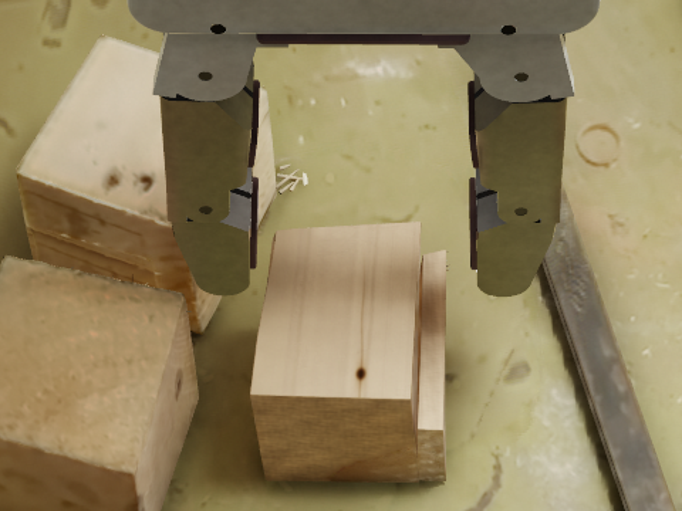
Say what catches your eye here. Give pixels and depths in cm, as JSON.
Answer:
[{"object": "light wooden block", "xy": [364, 310], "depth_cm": 95.2}, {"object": "hacksaw", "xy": [605, 403], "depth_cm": 99.5}]

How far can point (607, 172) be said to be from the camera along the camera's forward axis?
1.074 metres

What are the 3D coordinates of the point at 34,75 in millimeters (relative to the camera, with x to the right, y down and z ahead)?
(-139, -82, 1102)

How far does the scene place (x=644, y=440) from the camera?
0.986m

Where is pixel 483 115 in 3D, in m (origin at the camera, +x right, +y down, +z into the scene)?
(0.050, -0.049, 0.853)

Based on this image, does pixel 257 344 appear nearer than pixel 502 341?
Yes

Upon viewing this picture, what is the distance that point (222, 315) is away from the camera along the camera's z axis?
3.400 ft

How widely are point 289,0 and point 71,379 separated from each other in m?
0.212

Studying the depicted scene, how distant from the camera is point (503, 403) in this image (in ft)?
3.326

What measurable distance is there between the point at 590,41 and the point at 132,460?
0.327 meters

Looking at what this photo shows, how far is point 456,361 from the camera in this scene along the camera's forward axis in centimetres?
102.4

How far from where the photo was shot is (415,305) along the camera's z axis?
953 millimetres

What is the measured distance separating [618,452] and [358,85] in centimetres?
22.1

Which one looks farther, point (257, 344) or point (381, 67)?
point (381, 67)

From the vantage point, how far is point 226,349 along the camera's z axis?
40.45 inches

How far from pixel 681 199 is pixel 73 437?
30.6cm

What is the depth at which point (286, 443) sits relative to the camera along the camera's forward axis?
3.169 ft

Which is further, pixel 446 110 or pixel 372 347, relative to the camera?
pixel 446 110
